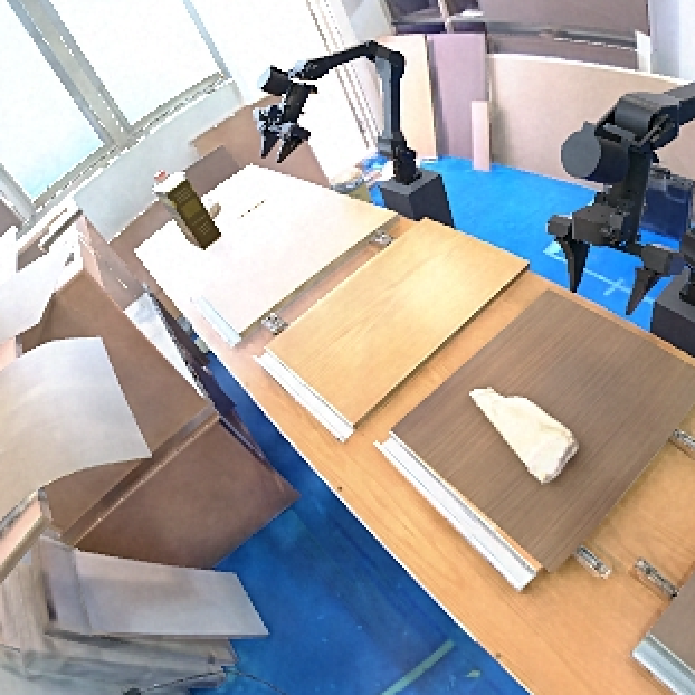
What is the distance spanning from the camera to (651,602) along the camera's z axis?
497mm

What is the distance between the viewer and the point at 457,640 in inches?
42.79

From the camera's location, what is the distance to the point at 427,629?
3.726 ft

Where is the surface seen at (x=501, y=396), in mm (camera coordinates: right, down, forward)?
(247, 76, 754)

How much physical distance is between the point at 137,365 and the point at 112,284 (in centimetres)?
78.0

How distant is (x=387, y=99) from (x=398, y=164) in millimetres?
198

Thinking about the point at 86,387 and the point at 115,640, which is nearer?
the point at 86,387

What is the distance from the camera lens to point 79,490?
44.23 inches

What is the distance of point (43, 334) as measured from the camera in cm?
91.0

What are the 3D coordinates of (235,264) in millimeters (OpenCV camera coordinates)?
(-324, -244, 1389)

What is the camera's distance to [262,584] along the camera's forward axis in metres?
1.397

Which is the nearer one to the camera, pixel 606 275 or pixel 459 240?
pixel 459 240

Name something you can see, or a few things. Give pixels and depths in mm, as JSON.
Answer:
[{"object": "white cloth", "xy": [541, 441], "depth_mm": 664}, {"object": "wooden door panel", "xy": [398, 334], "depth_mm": 962}]

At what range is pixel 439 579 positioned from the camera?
2.085 feet

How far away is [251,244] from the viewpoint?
4.840 ft

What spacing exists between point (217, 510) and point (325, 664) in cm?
55.9

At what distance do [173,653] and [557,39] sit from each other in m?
2.755

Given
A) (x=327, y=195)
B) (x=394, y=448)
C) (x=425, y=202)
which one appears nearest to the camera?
(x=394, y=448)
